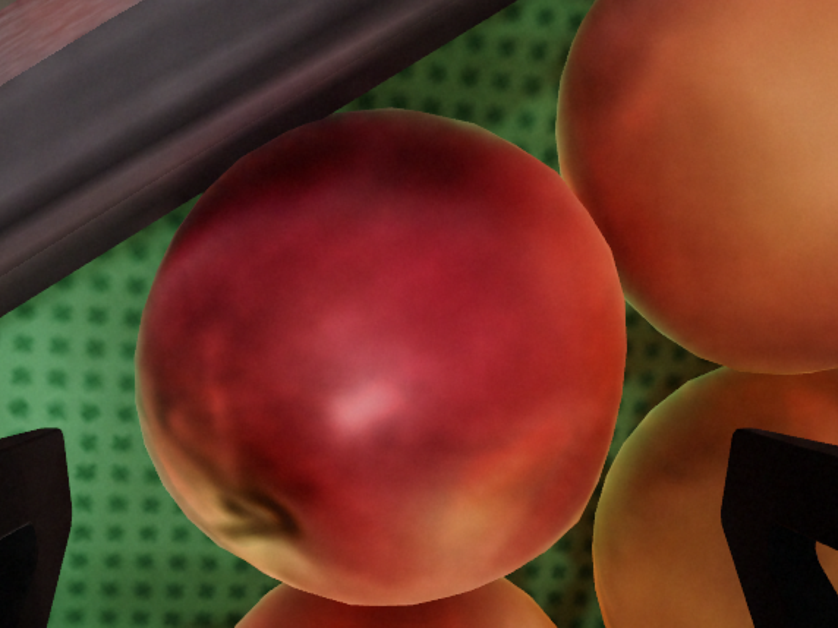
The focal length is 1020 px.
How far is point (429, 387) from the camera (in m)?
0.132
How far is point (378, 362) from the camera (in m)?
0.131
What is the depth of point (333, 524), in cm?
14.1
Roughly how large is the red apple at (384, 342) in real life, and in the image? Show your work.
True span ≈ 7.3 cm
Opposite edges: (327, 598), (435, 115)
Apparent span = √((435 - 327)² + (598 - 115)²) = 495 px
